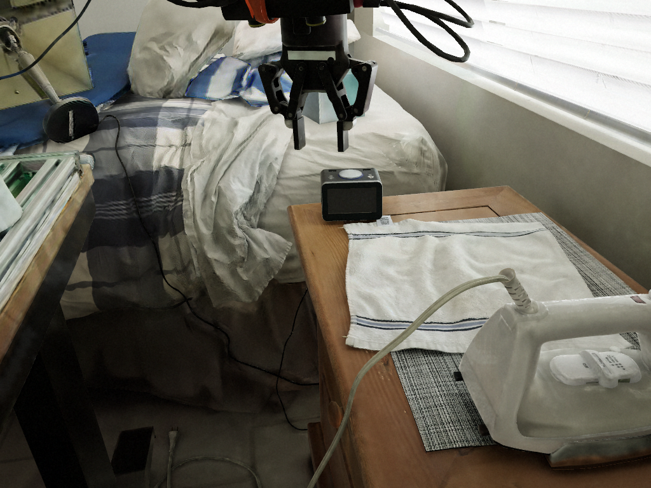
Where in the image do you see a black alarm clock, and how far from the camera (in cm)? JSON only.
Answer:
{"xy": [355, 188], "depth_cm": 83.8}

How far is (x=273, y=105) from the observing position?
24.64 inches

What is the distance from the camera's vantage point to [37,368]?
1.972ft

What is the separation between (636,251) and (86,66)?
1.318m

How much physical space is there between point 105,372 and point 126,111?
0.637 meters

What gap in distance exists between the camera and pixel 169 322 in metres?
1.194

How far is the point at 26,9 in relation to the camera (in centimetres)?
133.6

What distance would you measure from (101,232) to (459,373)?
849 millimetres

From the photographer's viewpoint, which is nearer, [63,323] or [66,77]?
[63,323]

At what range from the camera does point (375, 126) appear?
1.251 m

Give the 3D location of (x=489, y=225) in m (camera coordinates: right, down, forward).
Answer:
(0.259, -0.029, 0.821)

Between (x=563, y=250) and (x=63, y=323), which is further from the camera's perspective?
(x=563, y=250)

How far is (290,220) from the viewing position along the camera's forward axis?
2.909ft

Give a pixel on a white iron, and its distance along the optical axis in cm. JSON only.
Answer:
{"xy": [557, 410], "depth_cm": 42.4}

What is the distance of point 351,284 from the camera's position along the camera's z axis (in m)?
0.674

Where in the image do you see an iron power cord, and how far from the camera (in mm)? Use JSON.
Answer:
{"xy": [361, 373], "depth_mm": 458}

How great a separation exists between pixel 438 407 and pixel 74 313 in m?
0.916

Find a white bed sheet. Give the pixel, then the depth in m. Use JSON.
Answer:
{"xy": [233, 254], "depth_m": 1.088}

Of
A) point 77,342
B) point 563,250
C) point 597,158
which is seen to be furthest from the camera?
point 77,342

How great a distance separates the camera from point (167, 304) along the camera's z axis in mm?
1158

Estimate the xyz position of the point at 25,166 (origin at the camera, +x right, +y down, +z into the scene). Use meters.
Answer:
(-0.431, -0.112, 0.750)
